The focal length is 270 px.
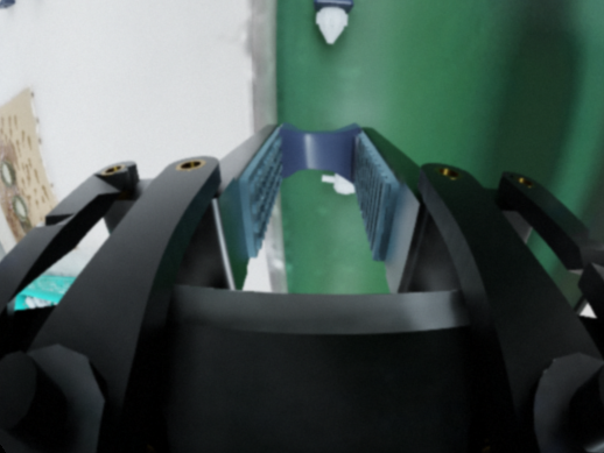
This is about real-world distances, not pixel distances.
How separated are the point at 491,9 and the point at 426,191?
178 mm

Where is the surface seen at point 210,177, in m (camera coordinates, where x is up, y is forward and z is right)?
(0.008, 0.043, -0.015)

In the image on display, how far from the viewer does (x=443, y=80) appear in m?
0.135

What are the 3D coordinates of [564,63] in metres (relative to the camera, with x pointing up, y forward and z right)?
(0.126, 0.109, 0.197)

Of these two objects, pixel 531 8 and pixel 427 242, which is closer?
pixel 427 242

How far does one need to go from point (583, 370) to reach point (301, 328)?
25 mm

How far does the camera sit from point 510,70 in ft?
0.405

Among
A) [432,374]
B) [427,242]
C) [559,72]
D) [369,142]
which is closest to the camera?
[432,374]

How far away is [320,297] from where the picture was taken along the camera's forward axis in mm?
27

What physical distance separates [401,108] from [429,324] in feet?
0.512

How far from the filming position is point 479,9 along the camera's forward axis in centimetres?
10.6

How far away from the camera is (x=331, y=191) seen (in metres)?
0.178

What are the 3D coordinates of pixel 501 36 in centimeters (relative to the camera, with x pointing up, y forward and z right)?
(12.6, 11.2, 12.8)

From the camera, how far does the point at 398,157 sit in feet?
0.229

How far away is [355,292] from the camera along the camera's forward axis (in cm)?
22.4

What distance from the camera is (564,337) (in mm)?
14

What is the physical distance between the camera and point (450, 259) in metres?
0.049

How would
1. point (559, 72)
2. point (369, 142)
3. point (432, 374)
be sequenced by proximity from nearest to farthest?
point (432, 374) → point (369, 142) → point (559, 72)

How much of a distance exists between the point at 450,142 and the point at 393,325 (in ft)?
0.563

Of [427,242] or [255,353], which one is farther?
[427,242]

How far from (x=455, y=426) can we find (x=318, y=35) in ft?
0.554

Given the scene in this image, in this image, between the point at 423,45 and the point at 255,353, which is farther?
the point at 423,45

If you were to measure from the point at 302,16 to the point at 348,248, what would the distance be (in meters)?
0.161
